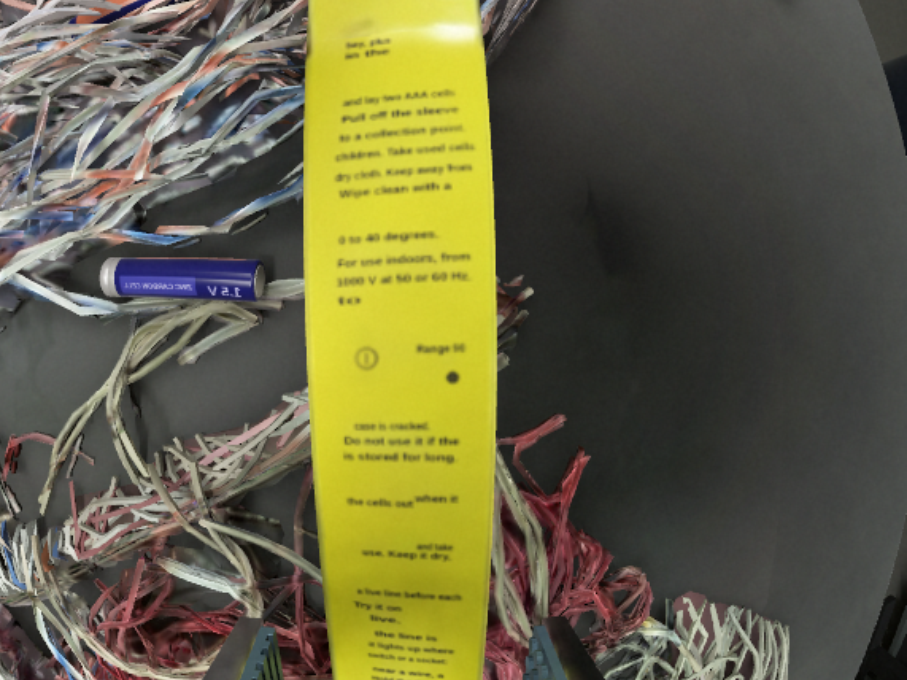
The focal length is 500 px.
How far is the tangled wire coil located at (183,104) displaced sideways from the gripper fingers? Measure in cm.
left: 4.3

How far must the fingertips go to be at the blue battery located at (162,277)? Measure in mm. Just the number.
103

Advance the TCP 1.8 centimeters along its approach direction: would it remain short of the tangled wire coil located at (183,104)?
no

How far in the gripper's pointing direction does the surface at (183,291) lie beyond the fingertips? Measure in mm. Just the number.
33

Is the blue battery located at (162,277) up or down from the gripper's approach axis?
up

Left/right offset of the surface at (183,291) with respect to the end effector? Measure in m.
left: 0.053

